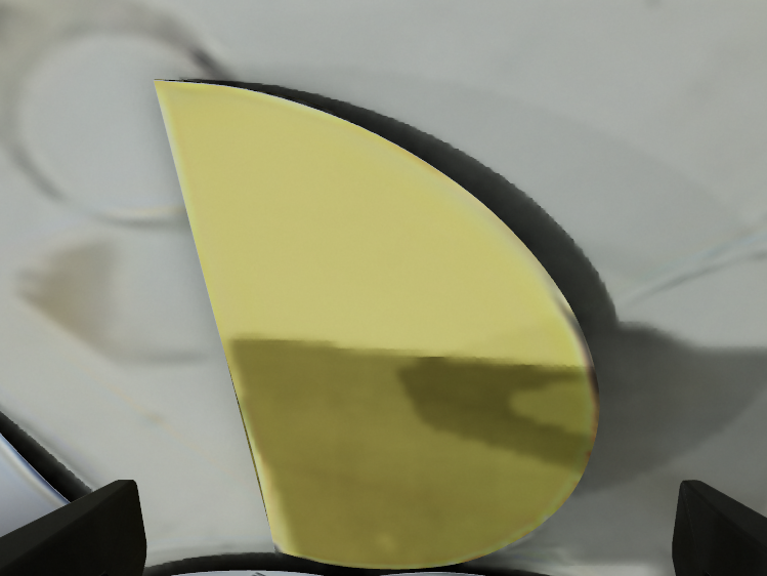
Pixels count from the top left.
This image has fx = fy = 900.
Given the gripper's current pointing direction, how far ahead of the fingertips is the folded yellow half-round sticker at (471, 419) (mm)? Answer: 24
How much does the wrist need to advance for the fingertips to be even with pixel (458, 379) (mm)? Answer: 22
Find the offset of pixel (329, 242) from the fingertip point, expressed in the gripper frame. In mm, please. Count right and down and forward as positive. Answer: (-12, -38, 18)
How far is pixel (425, 386) in front of your fingers, counting only the gripper's forward direction (mm)? Answer: 24
